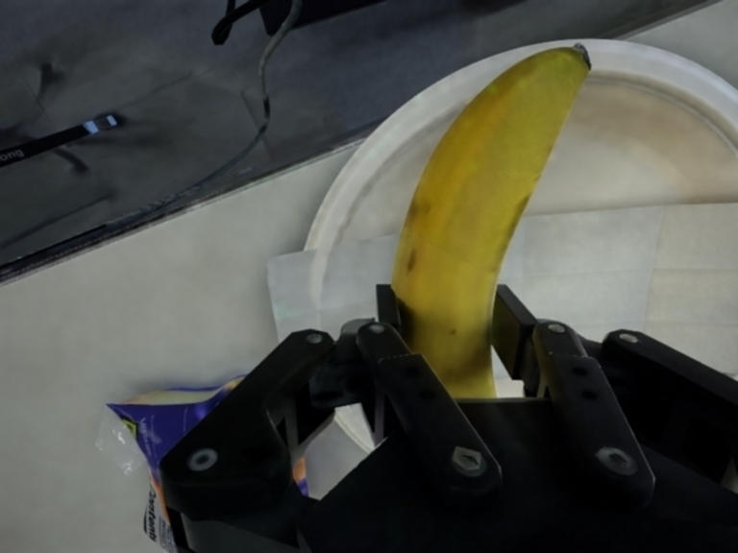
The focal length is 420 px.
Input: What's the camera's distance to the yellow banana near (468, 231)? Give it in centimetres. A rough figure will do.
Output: Around 13 centimeters.
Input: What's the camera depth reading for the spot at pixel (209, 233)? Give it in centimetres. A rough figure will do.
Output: Around 20 centimeters.
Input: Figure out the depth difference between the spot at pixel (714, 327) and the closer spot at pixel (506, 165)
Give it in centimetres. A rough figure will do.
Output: Around 7 centimeters.
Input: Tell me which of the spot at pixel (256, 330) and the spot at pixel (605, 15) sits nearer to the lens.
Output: The spot at pixel (256, 330).
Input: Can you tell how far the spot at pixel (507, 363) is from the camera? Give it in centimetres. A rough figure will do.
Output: Around 15 centimeters.
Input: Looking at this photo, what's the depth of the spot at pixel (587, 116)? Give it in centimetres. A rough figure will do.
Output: Around 18 centimeters.
